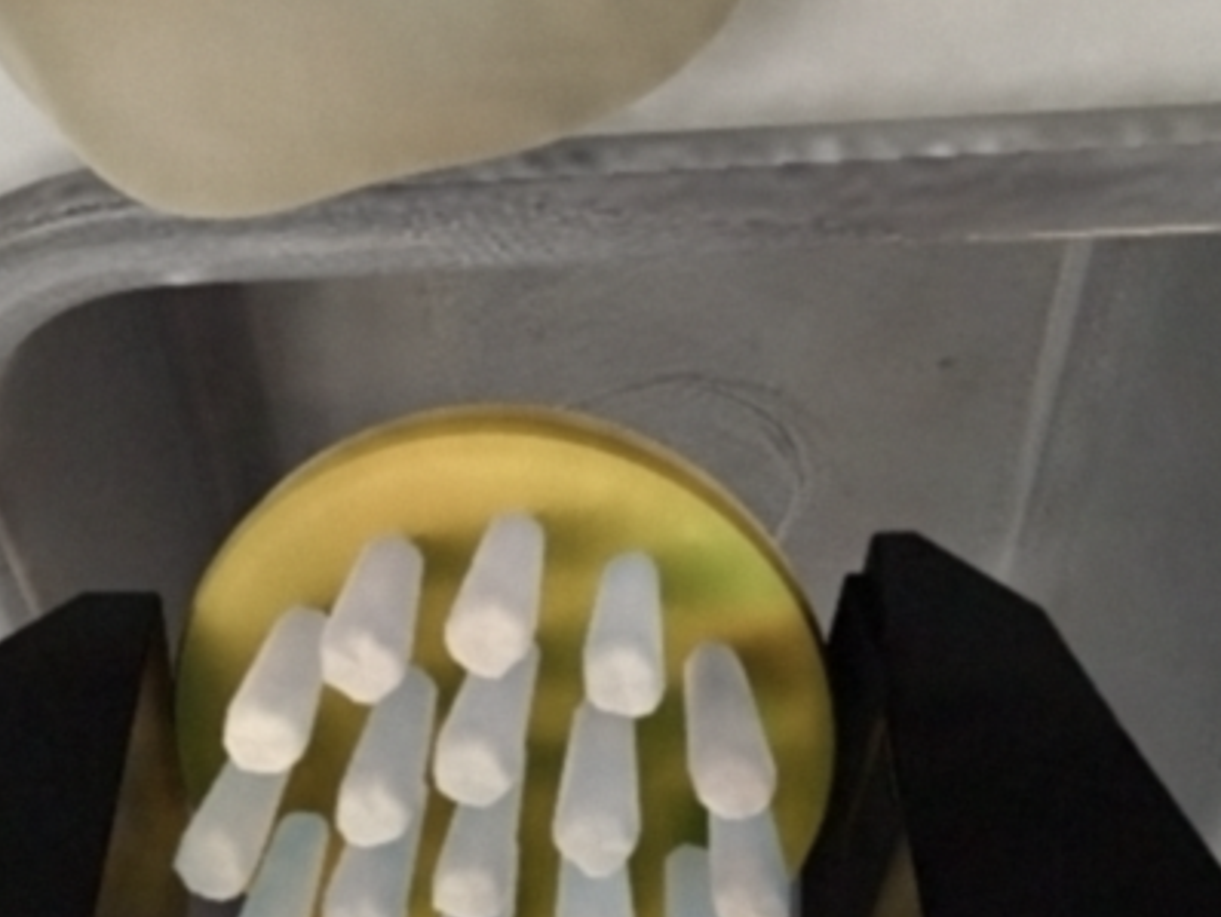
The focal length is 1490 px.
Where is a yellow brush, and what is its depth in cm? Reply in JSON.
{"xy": [498, 636], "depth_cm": 7.2}
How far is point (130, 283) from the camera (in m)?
0.15
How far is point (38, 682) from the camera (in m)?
0.08
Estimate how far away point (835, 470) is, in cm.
26.9
